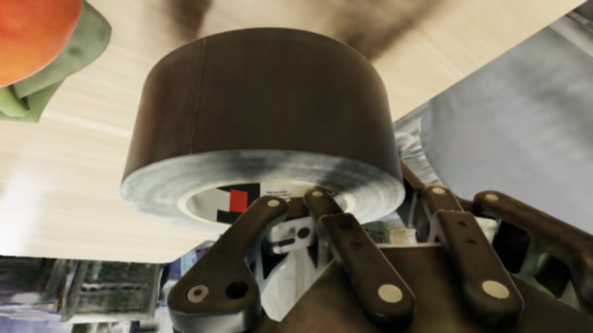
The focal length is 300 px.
> Estimate how far from the lens the tape roll seen at (x=284, y=130) is. [inches] Answer in JSON.
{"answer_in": 3.7}
> Which one is closer up, the spot at (x=313, y=29) or the spot at (x=505, y=196)? Answer in JSON.
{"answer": "spot at (x=505, y=196)"}
> Depth reading at the spot at (x=272, y=30), in inches? Answer in JSON.
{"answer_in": 4.3}
> Determine whether the spot at (x=271, y=238) is located at a distance greater than 3.3 in from the camera. Answer in JSON.
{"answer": true}
> Estimate the real-world distance between the tape roll seen at (x=284, y=130) and the spot at (x=271, y=238). [inches] Answer in JSON.
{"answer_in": 1.9}
